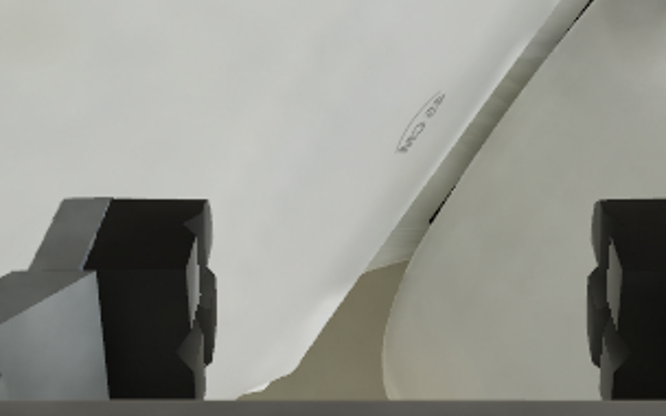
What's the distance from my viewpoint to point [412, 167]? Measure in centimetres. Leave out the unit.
48.6

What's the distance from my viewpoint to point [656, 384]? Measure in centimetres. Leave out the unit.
12.6

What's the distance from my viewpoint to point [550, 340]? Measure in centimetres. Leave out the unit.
57.3

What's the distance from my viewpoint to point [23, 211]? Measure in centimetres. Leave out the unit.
35.0

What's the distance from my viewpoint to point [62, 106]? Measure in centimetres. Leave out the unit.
33.1

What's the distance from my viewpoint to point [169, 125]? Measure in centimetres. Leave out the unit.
36.4

